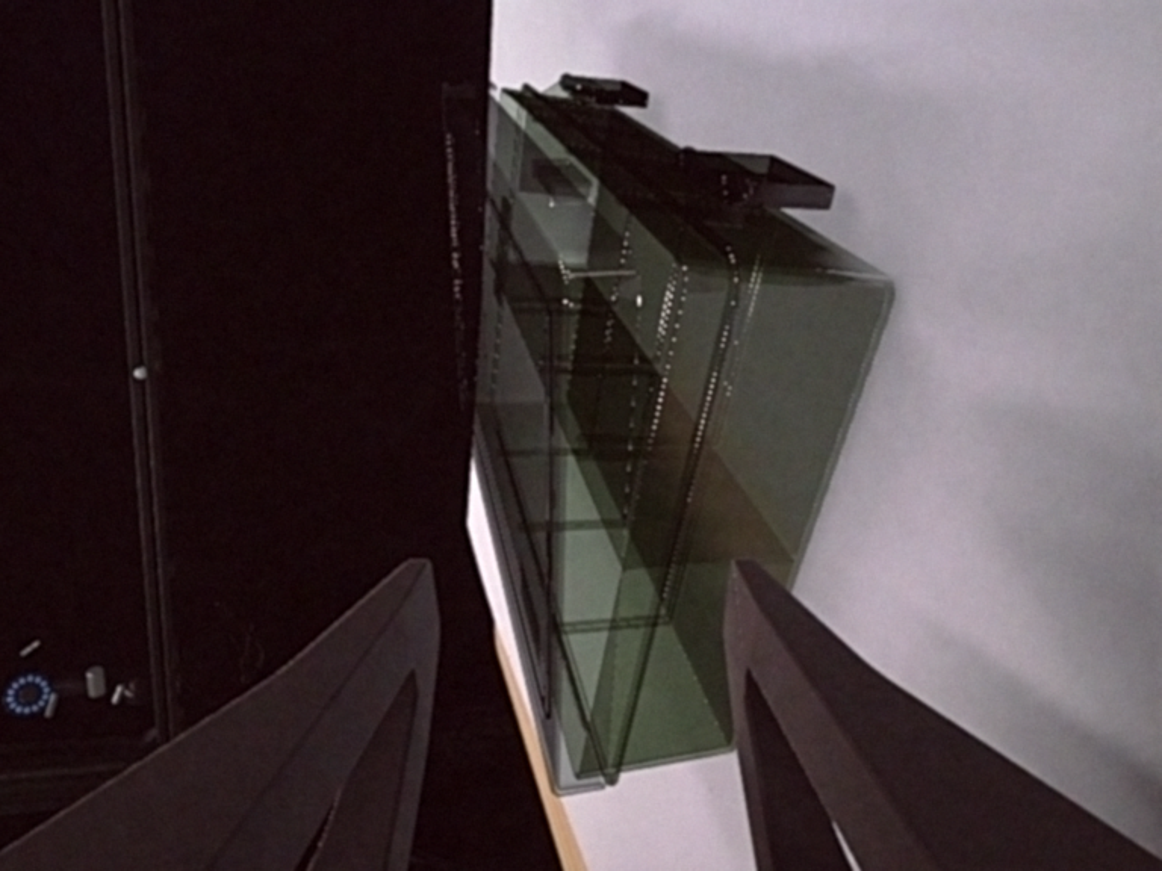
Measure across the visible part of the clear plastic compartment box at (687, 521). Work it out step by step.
Real size ≈ 15.8 cm
Opposite edges: (665, 137), (701, 758)
Size in the image = √((701 - 665)² + (758 - 137)²) = 622 px
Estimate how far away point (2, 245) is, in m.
1.172
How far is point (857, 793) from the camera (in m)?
0.063
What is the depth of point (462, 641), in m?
1.601
